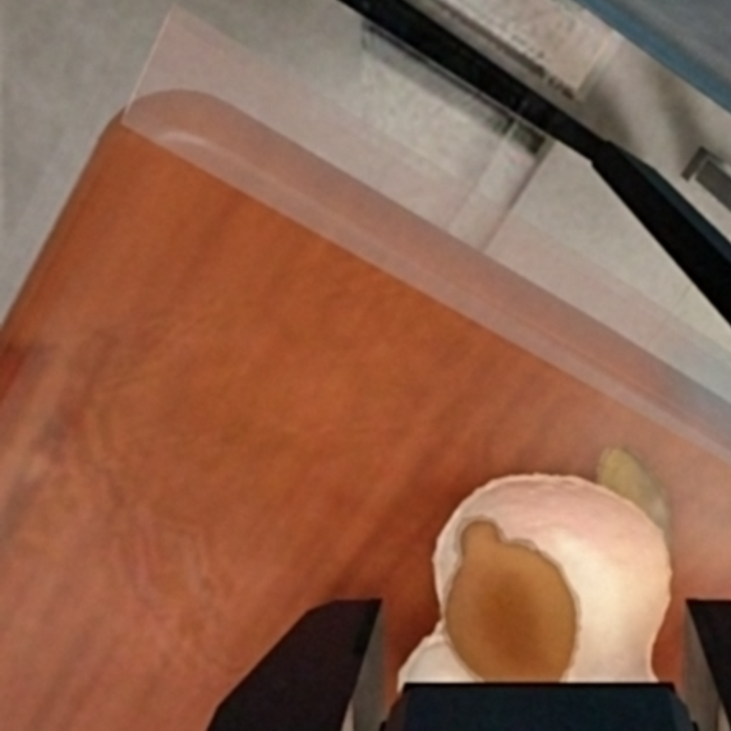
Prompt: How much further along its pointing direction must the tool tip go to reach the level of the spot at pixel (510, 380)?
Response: The spot at pixel (510, 380): 17 millimeters.

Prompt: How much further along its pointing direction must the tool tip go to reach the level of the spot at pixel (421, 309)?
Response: The spot at pixel (421, 309): 11 millimeters.

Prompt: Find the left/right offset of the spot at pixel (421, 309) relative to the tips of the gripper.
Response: Roughly 18 millimeters to the left for the spot at pixel (421, 309).

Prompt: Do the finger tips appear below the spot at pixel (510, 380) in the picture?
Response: Yes.

